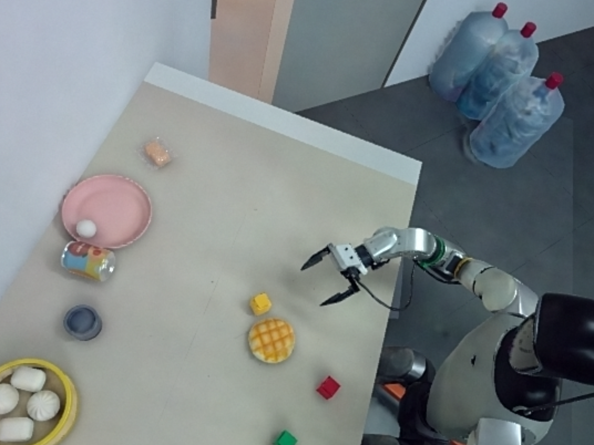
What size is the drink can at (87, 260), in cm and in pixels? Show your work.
Physical size ≈ 10.3 cm
Edge pixels: (63, 252), (112, 268)
Apparent size = sqrt((112 - 63)^2 + (268 - 252)^2) = 52 px
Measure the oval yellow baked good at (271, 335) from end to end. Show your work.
Physical size ≈ 9.7 cm
Edge pixels: (271, 317), (271, 363)
Apparent size = 363 - 317 = 46 px
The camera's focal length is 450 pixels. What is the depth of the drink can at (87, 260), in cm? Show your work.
Distance = focal length * physical size / apparent size = 450 * 10.3 / 52 = 89.1 cm
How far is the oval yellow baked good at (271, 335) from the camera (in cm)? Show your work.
Distance = focal length * physical size / apparent size = 450 * 9.7 / 46 = 94.9 cm
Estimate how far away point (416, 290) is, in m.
2.032
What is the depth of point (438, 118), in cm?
249.4
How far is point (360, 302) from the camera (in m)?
1.059
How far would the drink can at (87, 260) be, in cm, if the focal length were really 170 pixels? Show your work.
Distance = focal length * physical size / apparent size = 170 * 10.3 / 52 = 33.7 cm
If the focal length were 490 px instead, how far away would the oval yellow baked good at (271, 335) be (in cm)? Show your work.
Distance = focal length * physical size / apparent size = 490 * 9.7 / 46 = 103.3 cm
